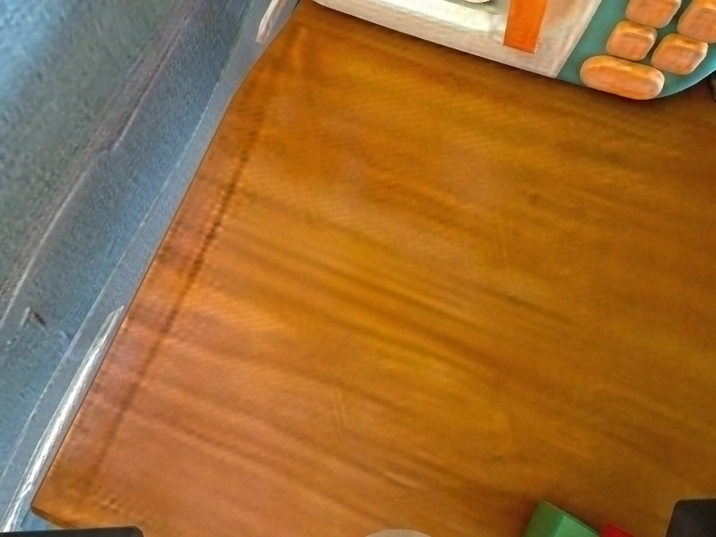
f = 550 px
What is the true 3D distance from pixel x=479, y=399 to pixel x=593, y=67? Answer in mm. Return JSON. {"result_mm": 167}
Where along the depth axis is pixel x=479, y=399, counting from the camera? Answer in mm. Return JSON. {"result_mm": 257}
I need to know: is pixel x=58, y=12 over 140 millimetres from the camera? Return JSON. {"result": true}
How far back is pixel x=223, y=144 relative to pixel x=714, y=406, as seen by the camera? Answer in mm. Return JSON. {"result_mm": 40}
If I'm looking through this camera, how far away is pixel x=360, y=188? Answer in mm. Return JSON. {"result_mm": 284}
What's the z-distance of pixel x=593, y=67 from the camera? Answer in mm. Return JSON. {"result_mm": 262}
